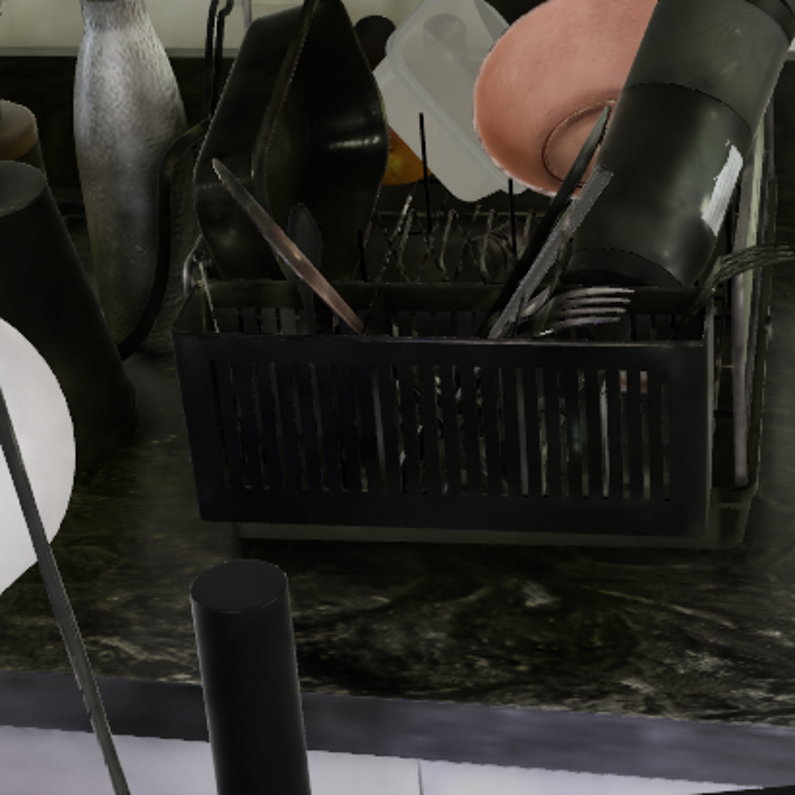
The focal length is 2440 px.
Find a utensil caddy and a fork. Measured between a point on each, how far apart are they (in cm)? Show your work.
Utensil caddy: pixel (652, 469), depth: about 119.4 cm
Fork: pixel (540, 325), depth: about 116.5 cm
Difference in the image plane: about 8.9 cm
Depth difference = 119.4 - 116.5 = 2.9 cm
Total distance = sqrt(difference in the image plane^2 + depth difference^2) = sqrt(8.9^2 + 2.9^2) = 9.4 cm
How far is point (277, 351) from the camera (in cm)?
119.8
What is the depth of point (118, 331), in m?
1.53
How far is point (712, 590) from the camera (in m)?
1.25
